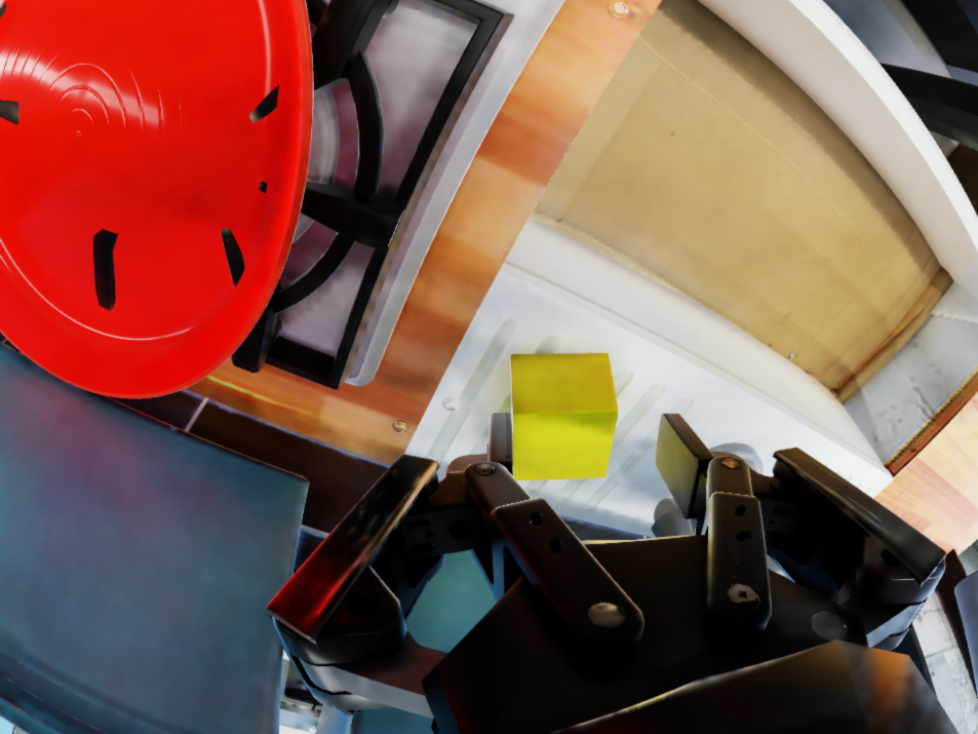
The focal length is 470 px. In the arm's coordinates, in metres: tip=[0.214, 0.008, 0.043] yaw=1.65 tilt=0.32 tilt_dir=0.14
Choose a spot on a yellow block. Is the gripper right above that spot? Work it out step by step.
Yellow block: pixel (564, 394)
Going straight down, the gripper lands at: (581, 418)
Gap right in the picture ≈ -0.006 m
Gap up in the picture ≈ 0.005 m
Picture right, in the arm's axes = (cos(yaw), sin(yaw)) = (cos(1.65), sin(1.65)) = (-0.079, 0.997)
Picture up, in the arm's axes = (-sin(yaw), cos(yaw)) = (-0.997, -0.079)
Move = gap right × picture right + gap up × picture up = -0.006 × (-0.079, 0.997) + 0.005 × (-0.997, -0.079) = (-0.005, -0.006) m
Target = tip + move = (0.214, 0.008) + (-0.005, -0.006) = (0.209, 0.002) m
Length of the move = √((-0.005)² + (-0.006)²) = 0.008 m
Lined up (within 0.02 m)? 0.008 < 0.02, so yes
